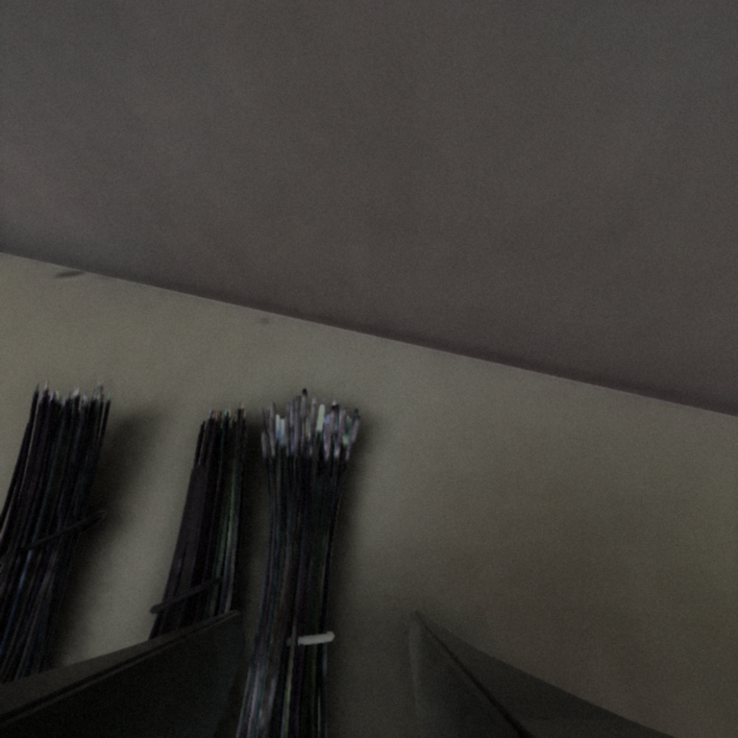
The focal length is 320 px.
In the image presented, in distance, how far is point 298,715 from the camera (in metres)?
0.08

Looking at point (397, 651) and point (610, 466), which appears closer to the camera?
point (397, 651)

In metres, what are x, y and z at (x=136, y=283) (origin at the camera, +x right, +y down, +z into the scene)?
(-0.137, -0.050, 0.187)

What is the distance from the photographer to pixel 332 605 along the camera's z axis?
0.10 metres

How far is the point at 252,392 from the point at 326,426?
0.153 feet

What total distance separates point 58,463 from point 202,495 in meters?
0.05

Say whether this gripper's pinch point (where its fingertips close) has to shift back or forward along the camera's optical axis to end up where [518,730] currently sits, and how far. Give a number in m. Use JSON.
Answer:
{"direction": "back", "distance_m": 0.055}

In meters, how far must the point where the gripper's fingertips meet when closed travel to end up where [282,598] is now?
0.02

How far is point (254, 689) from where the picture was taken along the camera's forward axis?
8.2cm

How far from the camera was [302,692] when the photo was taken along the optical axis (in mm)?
84

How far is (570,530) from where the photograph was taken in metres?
0.12

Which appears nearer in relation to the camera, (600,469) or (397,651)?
(397,651)

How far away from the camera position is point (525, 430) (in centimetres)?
13.8

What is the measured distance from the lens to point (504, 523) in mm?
119

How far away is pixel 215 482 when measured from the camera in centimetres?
11.1

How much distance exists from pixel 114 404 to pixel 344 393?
0.10 m

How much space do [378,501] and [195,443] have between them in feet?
0.26

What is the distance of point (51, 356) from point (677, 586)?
28.1 centimetres

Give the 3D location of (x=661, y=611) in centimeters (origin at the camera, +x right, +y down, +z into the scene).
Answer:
(9.6, 8.0, 10.4)

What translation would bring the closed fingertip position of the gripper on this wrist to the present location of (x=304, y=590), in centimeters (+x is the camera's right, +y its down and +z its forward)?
(-0.9, 0.0, 1.4)

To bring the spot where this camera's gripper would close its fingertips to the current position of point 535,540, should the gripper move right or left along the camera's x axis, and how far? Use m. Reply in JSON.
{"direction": "right", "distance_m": 0.072}

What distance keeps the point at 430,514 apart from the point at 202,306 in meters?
0.16

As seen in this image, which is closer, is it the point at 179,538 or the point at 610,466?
the point at 179,538

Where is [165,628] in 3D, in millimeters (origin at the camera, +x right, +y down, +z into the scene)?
(-58, 74, 90)

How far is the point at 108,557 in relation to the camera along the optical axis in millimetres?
112
